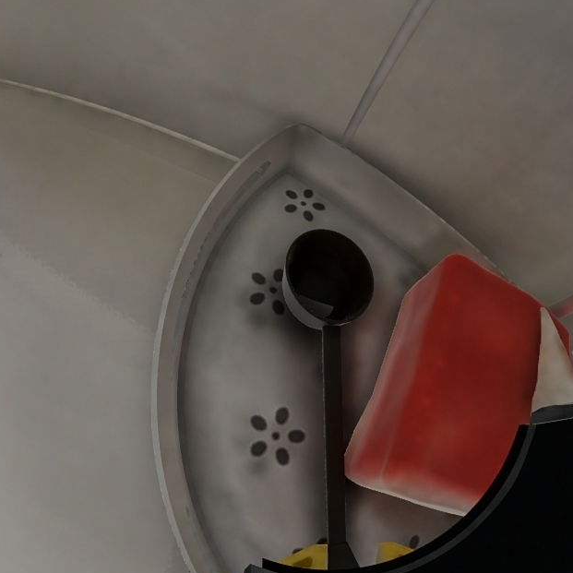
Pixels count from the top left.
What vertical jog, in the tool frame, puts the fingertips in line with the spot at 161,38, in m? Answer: up by 0.217 metres
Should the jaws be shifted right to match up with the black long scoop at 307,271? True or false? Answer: false
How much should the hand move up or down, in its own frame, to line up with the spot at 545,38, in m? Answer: up by 0.182 metres
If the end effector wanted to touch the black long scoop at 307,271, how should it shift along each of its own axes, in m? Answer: left by 0.019 metres; up by 0.076 metres; forward by 0.099 metres
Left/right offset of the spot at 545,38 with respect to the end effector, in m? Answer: right by 0.076 metres
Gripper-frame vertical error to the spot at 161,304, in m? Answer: up by 0.064 metres
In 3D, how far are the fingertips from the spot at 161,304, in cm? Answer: approximately 13.9 centimetres
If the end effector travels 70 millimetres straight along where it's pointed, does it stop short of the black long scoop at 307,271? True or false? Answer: true
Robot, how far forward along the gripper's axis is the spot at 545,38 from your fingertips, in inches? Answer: approximately 1.4 inches
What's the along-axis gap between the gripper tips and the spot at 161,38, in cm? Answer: approximately 9.3 centimetres
